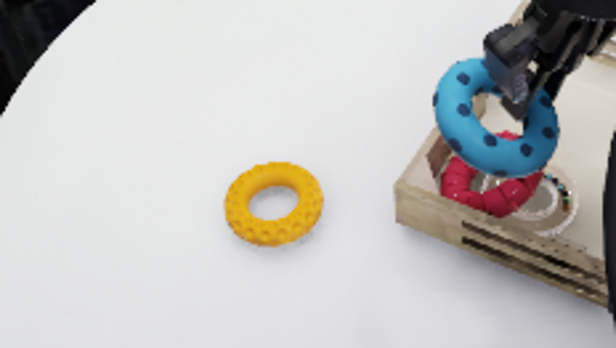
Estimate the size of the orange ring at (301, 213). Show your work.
Physical size ≈ 8.7 cm
Edges: (223, 204), (323, 204)
Size in the image = 323 − 223 = 100 px
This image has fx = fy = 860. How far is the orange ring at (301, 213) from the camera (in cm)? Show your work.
Depth = focal length × physical size ÷ size in the image = 860 × 8.7 ÷ 100 = 74.8 cm
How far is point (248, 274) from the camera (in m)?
0.719
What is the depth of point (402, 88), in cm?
84.7
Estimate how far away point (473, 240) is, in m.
0.718
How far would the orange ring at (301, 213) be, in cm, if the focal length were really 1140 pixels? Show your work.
Depth = focal length × physical size ÷ size in the image = 1140 × 8.7 ÷ 100 = 99.2 cm
